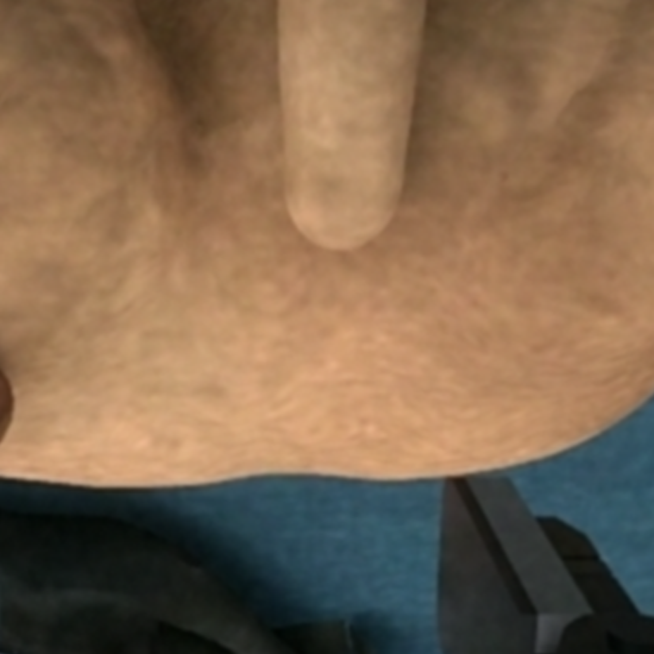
> Work out how far pixel (300, 350) is from the plush animal toy seen at (412, 191). Report lengths in cm. Leave out the unit.
3.5
> whats closer to the camera pixel (448, 569) or the plush animal toy seen at (412, 191)
pixel (448, 569)
> Report the depth difference of pixel (74, 552) with respect to pixel (300, 350). Report lengths in cm. Leave out the unit.
22.1
> Looking at this photo, what's the depth of pixel (239, 303)? Report lengths in cm. Leave out the unit.
22.5
> How far does pixel (602, 129) lie from the point of view of this shot? Report lengths in cm. Leave out the unit.
21.4
